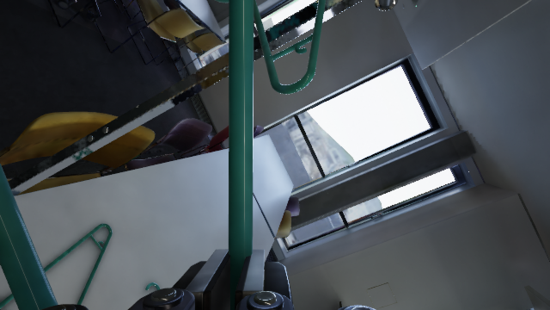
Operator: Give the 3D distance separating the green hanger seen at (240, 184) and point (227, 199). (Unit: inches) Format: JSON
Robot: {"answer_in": 58.3}
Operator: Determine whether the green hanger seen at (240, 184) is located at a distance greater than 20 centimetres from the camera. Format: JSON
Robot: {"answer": false}
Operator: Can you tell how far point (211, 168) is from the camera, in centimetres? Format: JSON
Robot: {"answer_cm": 151.1}
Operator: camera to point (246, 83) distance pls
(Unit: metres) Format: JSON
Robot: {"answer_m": 0.085}
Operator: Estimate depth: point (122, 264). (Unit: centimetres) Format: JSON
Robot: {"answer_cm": 74.4}
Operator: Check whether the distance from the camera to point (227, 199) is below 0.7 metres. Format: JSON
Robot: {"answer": false}
